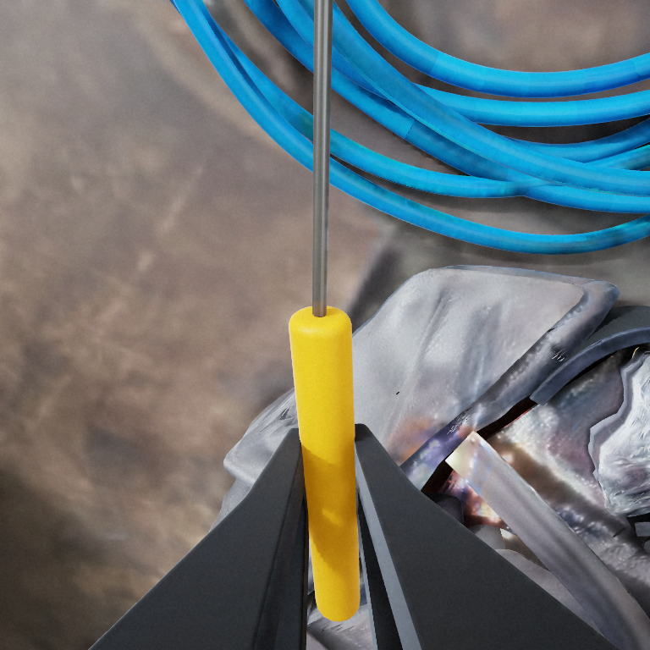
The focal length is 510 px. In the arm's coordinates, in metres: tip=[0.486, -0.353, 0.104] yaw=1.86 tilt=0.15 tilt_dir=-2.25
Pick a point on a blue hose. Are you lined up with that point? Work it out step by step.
Blue hose: at (405, 94)
Spot straight below the gripper: (345, 267)
Error right in the picture ~ 0.026 m
Error up in the picture ~ 0.077 m
Picture right, in the arm's axes = (cos(yaw), sin(yaw)) = (cos(1.86), sin(1.86)) = (-0.285, 0.958)
Picture up, in the arm's axes = (-sin(yaw), cos(yaw)) = (-0.958, -0.285)
Move = error right * picture right + error up * picture up = 0.026 * (-0.285, 0.958) + 0.077 * (-0.958, -0.285) = (-0.081, 0.003) m
Target = tip + move = (0.486, -0.353) + (-0.081, 0.003) = (0.405, -0.350) m
Length of the move = sqrt((-0.081)**2 + 0.003**2) = 0.081 m
Lined up (within 0.02 m)? 0.081 >= 0.02, so no
